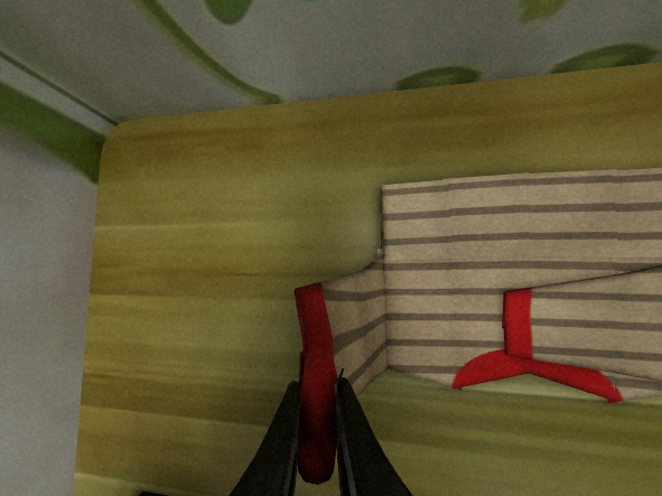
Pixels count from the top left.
**Question:** From where this photo was taken, how far away is point column 633, row 177?
A) 22.6 centimeters
B) 10.9 centimeters
C) 5.3 centimeters
D) 2.6 centimeters
**Answer:** A) 22.6 centimeters

**Question:** Say how far point column 198, row 220 is from point column 150, row 403.
A) 46.9 centimeters
B) 94.1 centimeters
C) 189.0 centimeters
D) 23.3 centimeters
**Answer:** D) 23.3 centimeters

**Question:** Which is farther from the spot the photo was taken from, point column 611, row 381 or point column 150, row 403?
A) point column 150, row 403
B) point column 611, row 381
**Answer:** A) point column 150, row 403

